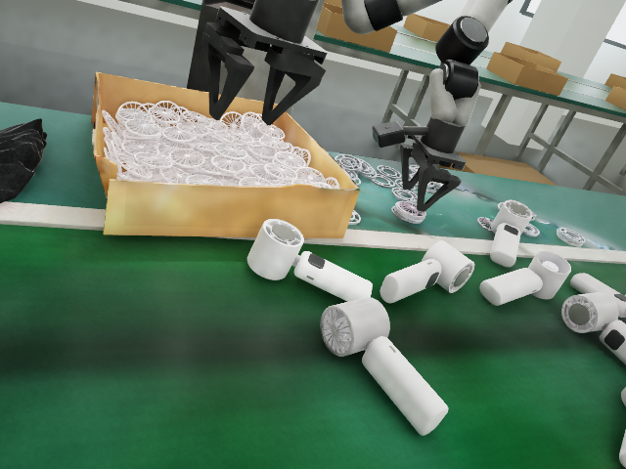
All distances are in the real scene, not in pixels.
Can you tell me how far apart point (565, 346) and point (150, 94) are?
736mm

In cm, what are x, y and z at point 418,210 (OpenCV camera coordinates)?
(17.2, -3.9, 85.1)

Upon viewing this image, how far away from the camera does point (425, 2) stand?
1.024 m

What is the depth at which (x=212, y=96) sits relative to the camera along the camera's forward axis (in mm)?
527

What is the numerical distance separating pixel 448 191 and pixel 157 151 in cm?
44.7

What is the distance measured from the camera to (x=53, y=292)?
0.508m

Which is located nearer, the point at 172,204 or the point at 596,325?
the point at 172,204

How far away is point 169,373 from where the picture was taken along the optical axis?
1.533ft

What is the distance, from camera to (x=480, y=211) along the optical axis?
40.55 inches

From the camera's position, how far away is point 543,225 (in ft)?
3.512

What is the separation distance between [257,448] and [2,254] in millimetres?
332

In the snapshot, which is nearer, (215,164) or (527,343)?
(527,343)

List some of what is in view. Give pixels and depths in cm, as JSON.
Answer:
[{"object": "black bag", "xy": [4, 152], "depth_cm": 62.3}, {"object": "white fan", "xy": [395, 377], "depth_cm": 50.3}]

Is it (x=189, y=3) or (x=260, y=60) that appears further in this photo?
(x=189, y=3)

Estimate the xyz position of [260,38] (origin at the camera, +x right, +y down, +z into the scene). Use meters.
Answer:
(-0.048, -0.178, 0.471)

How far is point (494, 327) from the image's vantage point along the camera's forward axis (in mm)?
694

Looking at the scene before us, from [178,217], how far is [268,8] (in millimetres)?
269

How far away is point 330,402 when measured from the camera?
19.54 inches
